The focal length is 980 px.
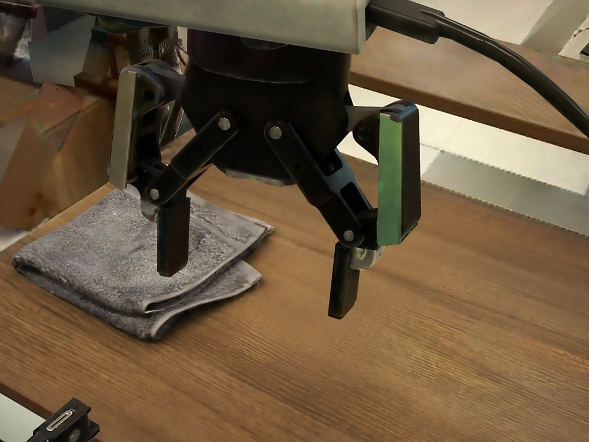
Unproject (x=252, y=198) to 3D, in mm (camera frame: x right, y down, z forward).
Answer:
(-42, -22, 989)

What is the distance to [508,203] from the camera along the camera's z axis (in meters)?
2.242

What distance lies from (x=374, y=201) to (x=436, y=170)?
1407mm

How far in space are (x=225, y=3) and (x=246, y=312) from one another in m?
0.526

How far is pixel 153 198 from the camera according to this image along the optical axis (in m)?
0.480

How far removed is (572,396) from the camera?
75.7 centimetres

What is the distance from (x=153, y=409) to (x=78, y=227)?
9.37 inches

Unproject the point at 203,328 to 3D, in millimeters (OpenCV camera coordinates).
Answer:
(-77, 91, 826)

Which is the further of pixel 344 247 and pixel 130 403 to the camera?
pixel 130 403

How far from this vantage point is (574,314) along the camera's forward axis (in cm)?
83.6

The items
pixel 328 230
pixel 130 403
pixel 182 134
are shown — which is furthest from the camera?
pixel 182 134

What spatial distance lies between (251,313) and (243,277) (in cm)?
4.2

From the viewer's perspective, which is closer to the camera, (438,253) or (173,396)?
(173,396)

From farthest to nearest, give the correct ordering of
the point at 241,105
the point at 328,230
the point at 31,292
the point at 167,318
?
1. the point at 328,230
2. the point at 31,292
3. the point at 167,318
4. the point at 241,105

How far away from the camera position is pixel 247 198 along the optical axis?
989 mm

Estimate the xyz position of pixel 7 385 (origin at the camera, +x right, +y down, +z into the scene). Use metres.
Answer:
(-0.226, 0.129, 0.774)

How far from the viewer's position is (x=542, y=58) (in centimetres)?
95.5

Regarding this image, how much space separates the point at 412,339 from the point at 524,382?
0.097 metres

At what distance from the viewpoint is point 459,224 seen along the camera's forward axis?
37.30 inches

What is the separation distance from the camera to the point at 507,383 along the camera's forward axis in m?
0.769

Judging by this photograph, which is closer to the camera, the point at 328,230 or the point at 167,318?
the point at 167,318

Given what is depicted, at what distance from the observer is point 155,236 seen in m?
0.884

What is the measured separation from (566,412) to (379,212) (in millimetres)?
383
